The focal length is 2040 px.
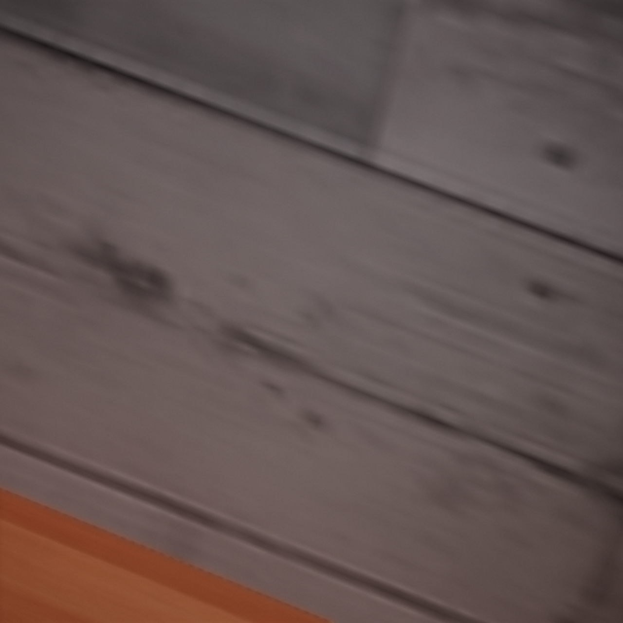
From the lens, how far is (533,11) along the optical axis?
349mm

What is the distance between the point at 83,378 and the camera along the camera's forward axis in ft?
1.44

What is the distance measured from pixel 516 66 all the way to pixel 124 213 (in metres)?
0.09

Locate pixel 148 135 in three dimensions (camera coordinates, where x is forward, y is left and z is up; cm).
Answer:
(39.3, 3.1, 3.4)

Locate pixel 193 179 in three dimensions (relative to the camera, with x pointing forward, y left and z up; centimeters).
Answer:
(39.6, 2.3, 2.6)

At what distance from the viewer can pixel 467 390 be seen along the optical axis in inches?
15.94

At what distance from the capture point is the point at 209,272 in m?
0.41

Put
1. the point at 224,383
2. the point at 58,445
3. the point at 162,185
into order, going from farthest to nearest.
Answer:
the point at 58,445 → the point at 224,383 → the point at 162,185

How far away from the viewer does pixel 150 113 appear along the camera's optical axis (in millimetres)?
390

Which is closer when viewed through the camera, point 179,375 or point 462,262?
point 462,262

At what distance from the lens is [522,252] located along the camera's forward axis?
0.38m

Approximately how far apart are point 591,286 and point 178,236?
0.08 m

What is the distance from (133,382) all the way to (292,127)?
3.17 inches

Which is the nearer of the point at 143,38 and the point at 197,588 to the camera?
the point at 143,38

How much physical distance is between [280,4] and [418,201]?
46 millimetres

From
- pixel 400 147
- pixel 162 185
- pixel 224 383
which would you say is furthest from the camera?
pixel 224 383

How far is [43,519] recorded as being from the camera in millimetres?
464

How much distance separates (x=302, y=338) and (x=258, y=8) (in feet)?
0.24

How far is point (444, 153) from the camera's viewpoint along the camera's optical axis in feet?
1.22

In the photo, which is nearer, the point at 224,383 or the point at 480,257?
the point at 480,257

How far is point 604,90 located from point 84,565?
0.17 m

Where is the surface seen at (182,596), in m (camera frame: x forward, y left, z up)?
(0.455, 0.029, -0.064)

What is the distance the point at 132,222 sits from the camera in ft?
1.34
